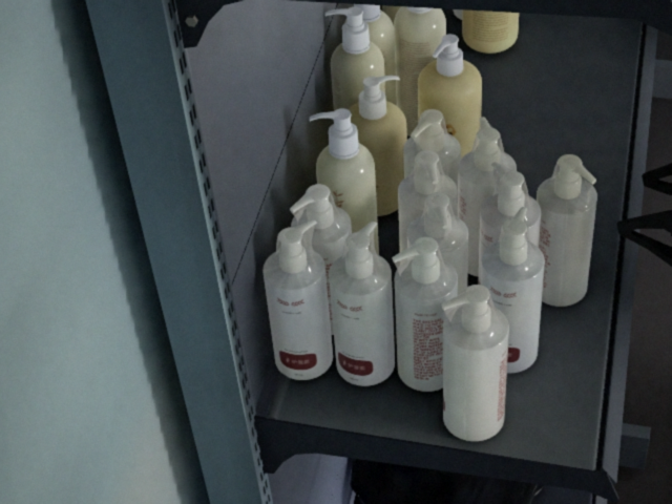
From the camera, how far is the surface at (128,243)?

1.15 m

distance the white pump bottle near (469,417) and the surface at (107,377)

0.34 m

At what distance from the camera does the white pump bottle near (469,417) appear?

1.21 m

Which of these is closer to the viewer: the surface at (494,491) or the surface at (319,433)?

the surface at (319,433)

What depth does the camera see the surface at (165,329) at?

1.28 m

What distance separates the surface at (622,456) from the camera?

2.57 m

